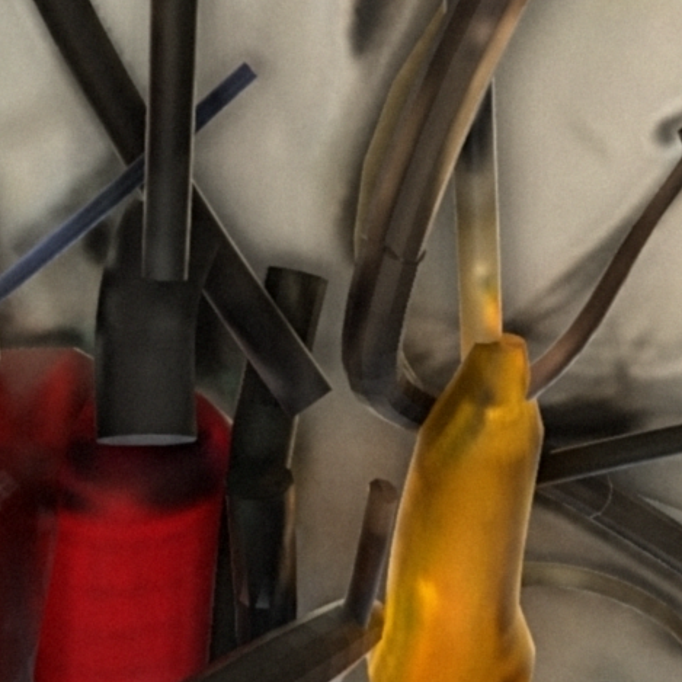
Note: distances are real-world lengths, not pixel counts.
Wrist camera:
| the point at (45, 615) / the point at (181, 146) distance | 5.0 centimetres. |
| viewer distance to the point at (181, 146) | 6.6 centimetres. |
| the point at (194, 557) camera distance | 8.3 centimetres. |
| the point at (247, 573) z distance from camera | 7.8 centimetres. |
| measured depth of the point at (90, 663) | 8.4 centimetres. |
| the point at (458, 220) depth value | 7.0 centimetres. |
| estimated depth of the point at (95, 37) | 7.5 centimetres. |
